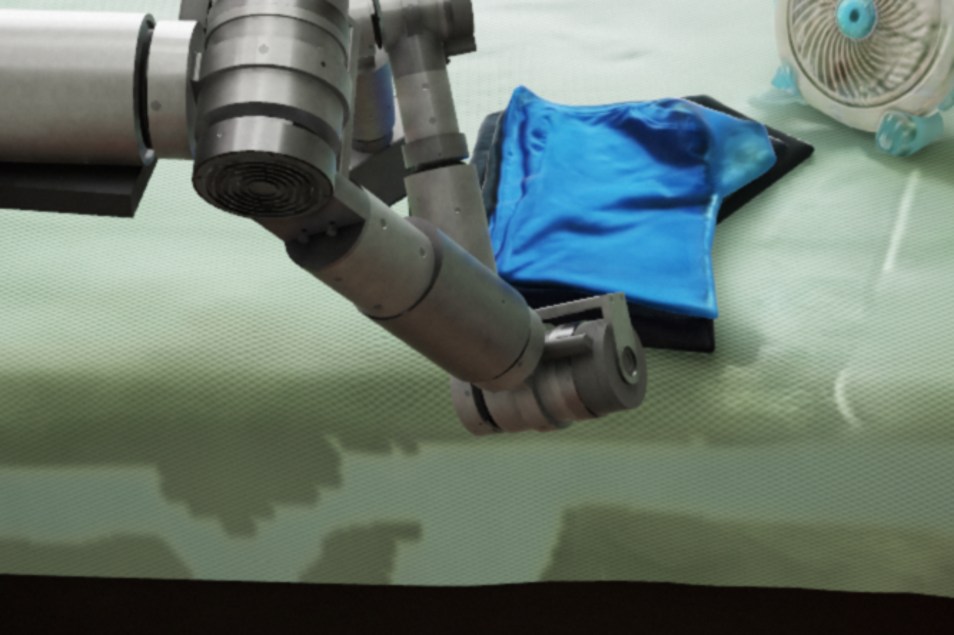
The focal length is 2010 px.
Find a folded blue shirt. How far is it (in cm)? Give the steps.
Location: (601, 185)
Edge pixels: (485, 174), (718, 212)
Apparent span = √((718 - 485)² + (212 - 174)²) = 236 px
Physical span ≈ 23.4 cm
Depth = focal length · physical span / apparent span = 2010 · 23.4 / 236 = 199.3 cm
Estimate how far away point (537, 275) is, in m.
1.88
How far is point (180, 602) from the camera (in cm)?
209.9
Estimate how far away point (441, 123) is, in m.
1.62
